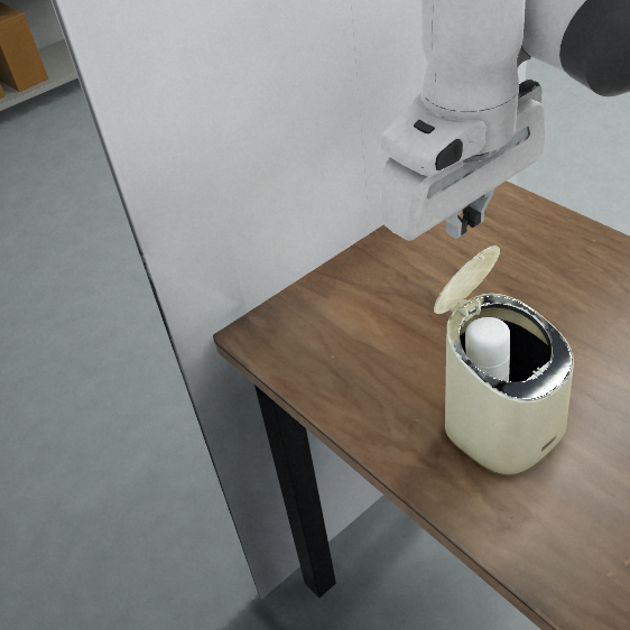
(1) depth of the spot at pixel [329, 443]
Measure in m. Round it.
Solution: ~0.98 m.
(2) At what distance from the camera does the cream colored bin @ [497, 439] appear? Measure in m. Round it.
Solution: ~0.87 m.
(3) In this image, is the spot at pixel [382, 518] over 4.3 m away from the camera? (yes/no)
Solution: No.
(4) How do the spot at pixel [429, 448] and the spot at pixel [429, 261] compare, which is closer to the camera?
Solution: The spot at pixel [429, 448].
